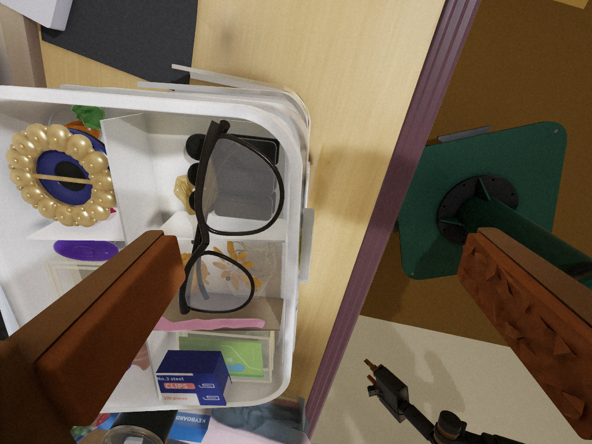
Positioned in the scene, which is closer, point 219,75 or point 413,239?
point 219,75

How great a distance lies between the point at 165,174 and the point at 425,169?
867 mm

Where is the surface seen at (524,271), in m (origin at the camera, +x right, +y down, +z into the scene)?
(0.039, 0.008, 0.049)

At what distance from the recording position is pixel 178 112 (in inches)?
6.07

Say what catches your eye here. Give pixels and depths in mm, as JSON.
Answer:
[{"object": "black eyeglasses", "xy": [250, 170], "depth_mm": 152}, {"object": "pink strip", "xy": [192, 323], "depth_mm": 223}, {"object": "blue paper clip box", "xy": [204, 388], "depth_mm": 231}, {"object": "gold round buckle", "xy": [34, 145], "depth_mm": 168}]

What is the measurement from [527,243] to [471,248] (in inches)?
31.24

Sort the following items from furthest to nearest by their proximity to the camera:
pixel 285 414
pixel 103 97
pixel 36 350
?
pixel 285 414
pixel 103 97
pixel 36 350

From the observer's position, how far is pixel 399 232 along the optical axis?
100.5cm

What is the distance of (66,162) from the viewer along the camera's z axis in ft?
0.593

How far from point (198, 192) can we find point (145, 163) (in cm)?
7.7

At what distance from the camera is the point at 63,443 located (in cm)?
3.9

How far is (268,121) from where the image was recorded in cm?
15.8

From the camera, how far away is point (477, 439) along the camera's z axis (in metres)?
0.727

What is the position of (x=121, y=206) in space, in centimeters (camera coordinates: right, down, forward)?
(-10.8, -0.9, 17.8)

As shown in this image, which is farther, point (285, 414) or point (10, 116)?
point (285, 414)

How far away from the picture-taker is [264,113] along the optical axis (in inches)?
6.34

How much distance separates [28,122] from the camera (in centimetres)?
19.2

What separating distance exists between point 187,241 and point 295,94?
0.694ft
